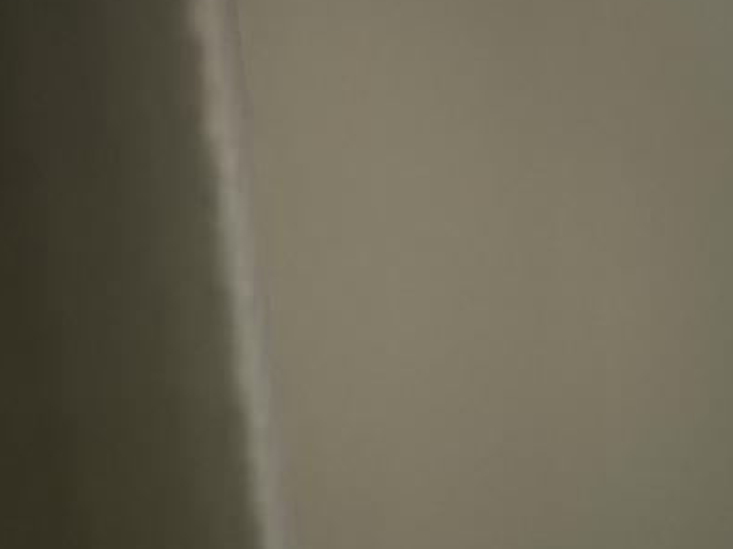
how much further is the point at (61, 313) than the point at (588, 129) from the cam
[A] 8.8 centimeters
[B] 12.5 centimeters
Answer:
[B] 12.5 centimeters
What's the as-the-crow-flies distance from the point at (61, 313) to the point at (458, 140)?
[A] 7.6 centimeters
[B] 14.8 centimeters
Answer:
[B] 14.8 centimeters
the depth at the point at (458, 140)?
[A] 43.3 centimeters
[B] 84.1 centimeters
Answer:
[B] 84.1 centimeters
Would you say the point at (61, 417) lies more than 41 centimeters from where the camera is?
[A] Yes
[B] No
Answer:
[A] Yes
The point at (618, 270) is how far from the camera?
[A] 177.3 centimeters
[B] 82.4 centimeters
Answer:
[B] 82.4 centimeters
